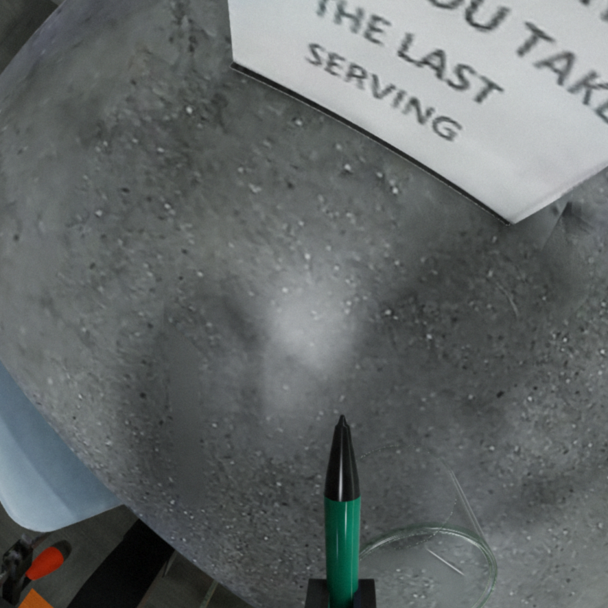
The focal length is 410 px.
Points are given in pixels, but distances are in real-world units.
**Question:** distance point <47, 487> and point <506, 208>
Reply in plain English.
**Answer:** Estimated: 523 millimeters.

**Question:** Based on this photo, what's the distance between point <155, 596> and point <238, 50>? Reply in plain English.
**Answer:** That's roughly 1855 millimeters.

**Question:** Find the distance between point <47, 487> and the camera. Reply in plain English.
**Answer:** Close to 385 millimeters.

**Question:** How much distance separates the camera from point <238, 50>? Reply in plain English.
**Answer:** Around 219 millimeters.

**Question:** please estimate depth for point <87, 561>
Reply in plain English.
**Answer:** I'd estimate 1365 millimeters.

